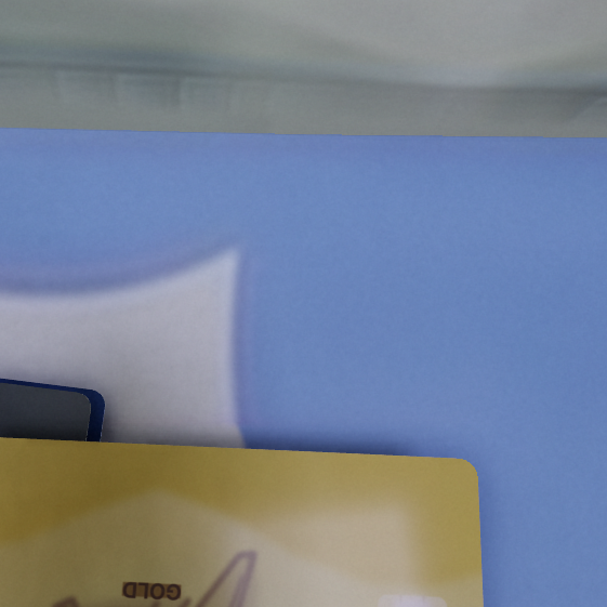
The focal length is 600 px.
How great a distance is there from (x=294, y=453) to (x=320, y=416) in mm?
26

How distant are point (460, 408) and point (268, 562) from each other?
5.8cm

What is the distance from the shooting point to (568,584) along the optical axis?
12.9 cm

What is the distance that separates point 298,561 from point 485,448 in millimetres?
55

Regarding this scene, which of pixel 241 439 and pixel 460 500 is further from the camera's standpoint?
pixel 241 439

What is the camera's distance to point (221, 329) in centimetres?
12.6

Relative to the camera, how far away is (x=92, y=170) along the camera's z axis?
12.8 cm

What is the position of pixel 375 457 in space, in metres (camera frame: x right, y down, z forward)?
(0.012, 0.026, 0.102)

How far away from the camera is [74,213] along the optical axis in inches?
4.93

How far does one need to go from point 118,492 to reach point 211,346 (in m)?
0.039

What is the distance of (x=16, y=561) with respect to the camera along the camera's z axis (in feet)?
0.292

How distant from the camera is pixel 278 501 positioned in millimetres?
97

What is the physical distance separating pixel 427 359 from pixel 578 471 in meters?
0.040

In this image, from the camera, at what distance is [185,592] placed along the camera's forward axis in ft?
0.298

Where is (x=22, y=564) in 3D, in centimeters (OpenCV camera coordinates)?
(-4.6, 4.2, 8.9)

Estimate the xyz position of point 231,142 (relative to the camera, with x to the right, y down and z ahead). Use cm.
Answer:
(-1.7, -3.5, 13.5)

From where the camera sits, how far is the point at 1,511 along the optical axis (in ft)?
0.299

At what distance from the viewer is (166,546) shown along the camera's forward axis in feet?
0.304
